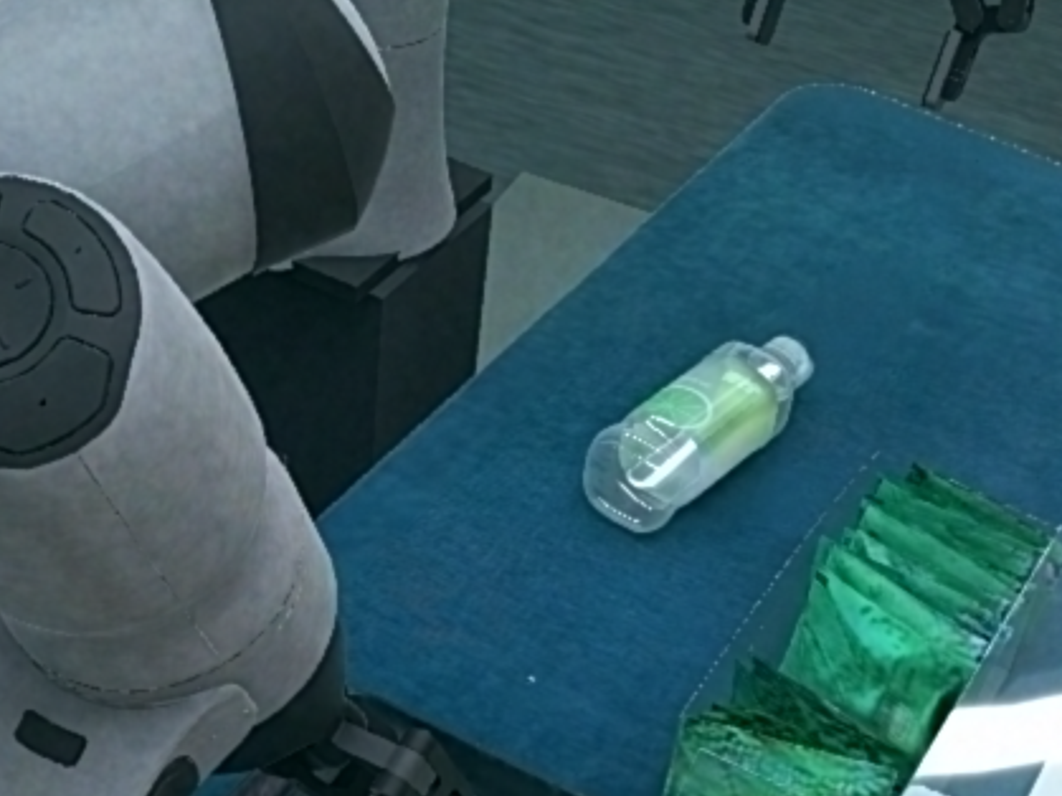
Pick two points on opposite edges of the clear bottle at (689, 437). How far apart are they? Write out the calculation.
Physical size ≈ 5.9 cm
Edge pixels: (656, 394), (720, 476)
Size in pixels = √((720 - 656)² + (476 - 394)²) = 104 px
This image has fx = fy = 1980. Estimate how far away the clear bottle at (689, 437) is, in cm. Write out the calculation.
Depth = focal length · physical size / size in pixels = 1980 · 5.9 / 104 = 112.3 cm
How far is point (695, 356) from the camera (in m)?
1.239
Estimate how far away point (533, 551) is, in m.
1.076
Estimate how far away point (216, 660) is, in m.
0.546
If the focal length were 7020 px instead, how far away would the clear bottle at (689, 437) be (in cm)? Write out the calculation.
Depth = focal length · physical size / size in pixels = 7020 · 5.9 / 104 = 398.2 cm
